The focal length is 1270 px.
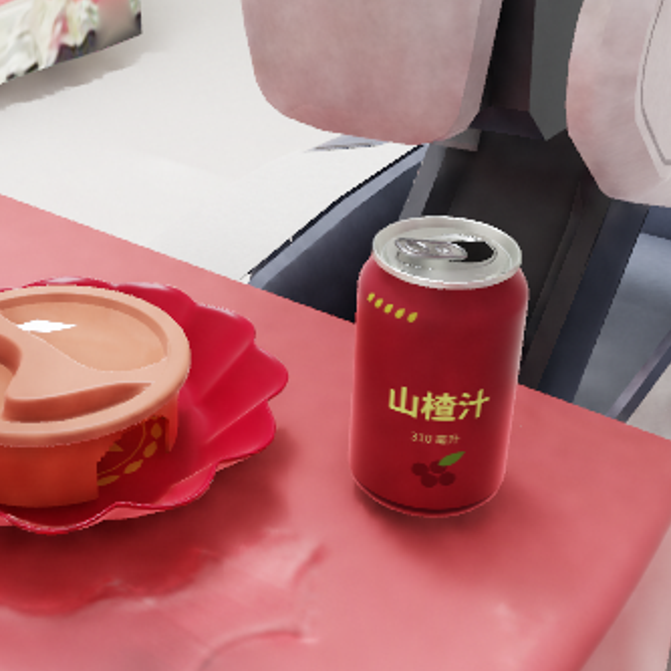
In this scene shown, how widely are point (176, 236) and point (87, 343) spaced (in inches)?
19.25

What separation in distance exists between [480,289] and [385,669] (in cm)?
14.4

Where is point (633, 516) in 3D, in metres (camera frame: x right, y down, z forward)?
(0.124, 0.075, 0.545)

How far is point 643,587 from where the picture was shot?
1.758ft

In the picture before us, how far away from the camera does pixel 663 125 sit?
2.376ft

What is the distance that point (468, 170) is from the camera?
1073 millimetres

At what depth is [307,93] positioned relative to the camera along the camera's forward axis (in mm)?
696

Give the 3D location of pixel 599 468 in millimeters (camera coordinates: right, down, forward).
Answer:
(115, 58, 573)

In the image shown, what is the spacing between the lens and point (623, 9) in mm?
635

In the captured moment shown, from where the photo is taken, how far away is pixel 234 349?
59.8 cm

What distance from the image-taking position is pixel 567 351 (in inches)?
40.10

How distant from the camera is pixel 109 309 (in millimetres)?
589

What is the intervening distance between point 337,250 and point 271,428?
529mm

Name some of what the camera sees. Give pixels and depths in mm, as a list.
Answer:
- orange container [103, 359]: 568 mm

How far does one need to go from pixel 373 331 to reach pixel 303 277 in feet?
1.69
